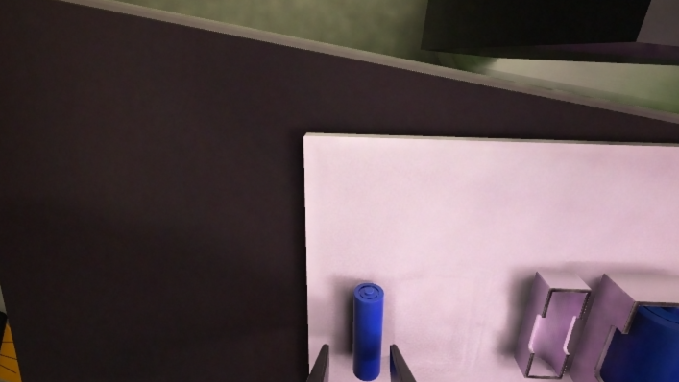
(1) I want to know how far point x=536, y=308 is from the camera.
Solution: 16.2cm
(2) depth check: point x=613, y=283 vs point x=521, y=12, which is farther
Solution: Point x=521, y=12
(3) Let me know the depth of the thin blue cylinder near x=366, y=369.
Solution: 17.3cm
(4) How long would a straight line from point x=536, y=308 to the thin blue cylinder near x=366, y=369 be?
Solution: 8.7cm
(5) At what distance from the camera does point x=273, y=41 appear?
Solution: 14.1cm
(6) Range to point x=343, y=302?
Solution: 17.6cm
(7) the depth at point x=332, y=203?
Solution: 15.6cm
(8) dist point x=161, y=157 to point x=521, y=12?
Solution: 24.2cm
